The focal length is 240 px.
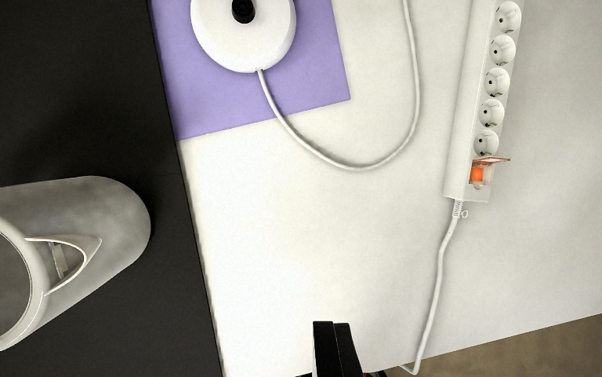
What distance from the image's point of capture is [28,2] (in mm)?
287

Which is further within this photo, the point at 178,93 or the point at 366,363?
the point at 366,363

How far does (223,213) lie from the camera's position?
1.169 ft

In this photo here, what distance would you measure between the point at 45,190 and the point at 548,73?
2.230 feet

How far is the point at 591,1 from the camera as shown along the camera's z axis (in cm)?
38.3

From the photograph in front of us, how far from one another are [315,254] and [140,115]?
0.312m

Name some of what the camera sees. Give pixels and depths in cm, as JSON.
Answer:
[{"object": "white power strip", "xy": [487, 29], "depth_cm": 33.0}, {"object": "kettle power cord", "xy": [410, 33], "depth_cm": 35.0}, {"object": "power strip cable", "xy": [424, 336], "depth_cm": 40.8}, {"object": "purple mat", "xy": [221, 93], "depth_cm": 33.3}]

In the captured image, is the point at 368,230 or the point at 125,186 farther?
the point at 368,230

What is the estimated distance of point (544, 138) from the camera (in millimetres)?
404

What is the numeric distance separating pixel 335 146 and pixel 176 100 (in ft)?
0.752

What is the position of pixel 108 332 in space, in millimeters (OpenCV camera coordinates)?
(-278, 208, 350)

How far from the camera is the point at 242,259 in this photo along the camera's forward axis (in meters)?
0.369

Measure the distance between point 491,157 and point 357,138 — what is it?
7.01 inches

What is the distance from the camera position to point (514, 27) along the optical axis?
1.106 ft

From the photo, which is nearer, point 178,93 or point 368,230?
point 178,93

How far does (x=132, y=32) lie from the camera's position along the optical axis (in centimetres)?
30.3

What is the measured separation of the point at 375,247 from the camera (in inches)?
15.45

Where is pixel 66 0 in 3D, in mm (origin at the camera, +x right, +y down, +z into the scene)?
(-281, -225, 291)
